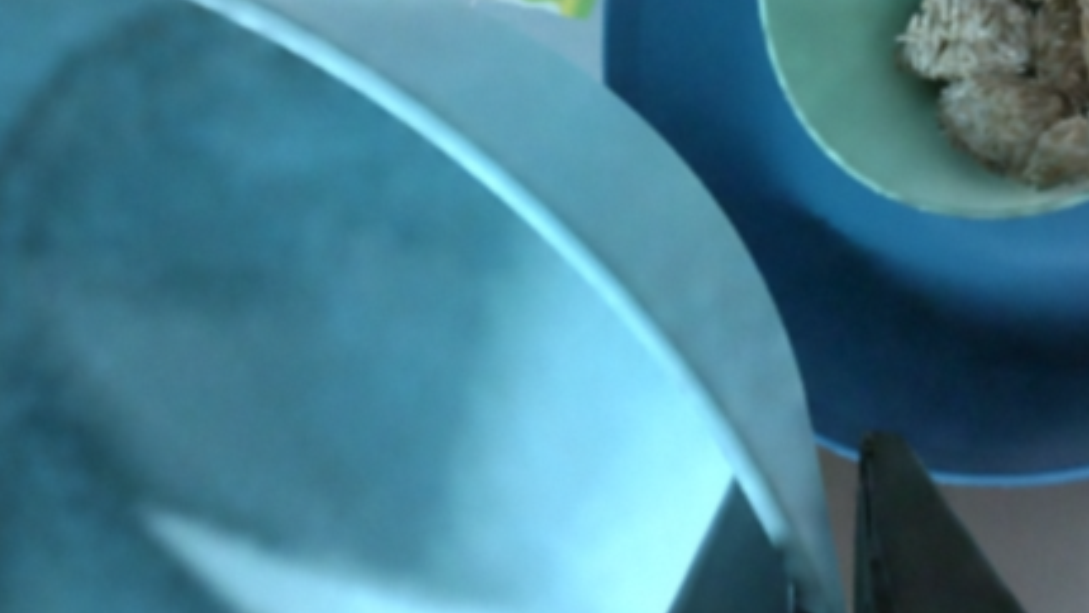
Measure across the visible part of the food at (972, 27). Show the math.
Real size ≈ 3.0 cm
Edge pixels: (896, 41), (1030, 17)
Apparent size = √((1030 − 896)² + (41 − 17)²) = 136 px
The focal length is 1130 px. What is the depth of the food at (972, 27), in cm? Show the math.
Distance = focal length × real size ÷ apparent size = 1130 × 3.0 ÷ 136 = 24.9 cm
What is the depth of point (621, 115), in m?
0.095
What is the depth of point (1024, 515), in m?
0.244
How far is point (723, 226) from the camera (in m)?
0.097
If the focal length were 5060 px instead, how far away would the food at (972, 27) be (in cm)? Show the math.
Distance = focal length × real size ÷ apparent size = 5060 × 3.0 ÷ 136 = 111.6 cm
